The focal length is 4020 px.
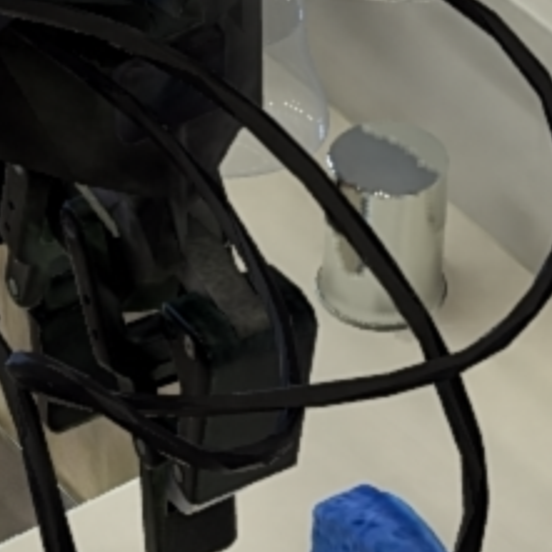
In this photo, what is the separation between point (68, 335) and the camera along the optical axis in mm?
964

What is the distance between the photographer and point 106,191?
2.884 ft

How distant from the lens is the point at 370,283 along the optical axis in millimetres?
1319

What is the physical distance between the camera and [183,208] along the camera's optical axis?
0.870m

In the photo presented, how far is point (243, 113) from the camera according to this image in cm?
79.5

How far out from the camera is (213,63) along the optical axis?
0.847 m

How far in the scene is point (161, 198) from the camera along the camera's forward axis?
2.835ft

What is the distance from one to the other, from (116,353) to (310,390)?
0.138 m

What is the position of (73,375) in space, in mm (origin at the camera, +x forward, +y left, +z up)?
(725, 37, -18)

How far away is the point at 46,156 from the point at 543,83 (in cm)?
12.3

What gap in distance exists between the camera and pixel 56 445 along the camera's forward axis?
4.903ft

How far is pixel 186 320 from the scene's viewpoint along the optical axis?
2.819 feet

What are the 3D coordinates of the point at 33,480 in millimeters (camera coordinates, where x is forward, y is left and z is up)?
(744, 45, -38)

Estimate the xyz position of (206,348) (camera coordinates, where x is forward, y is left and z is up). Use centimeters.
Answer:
(85.4, 1.5, -1.5)
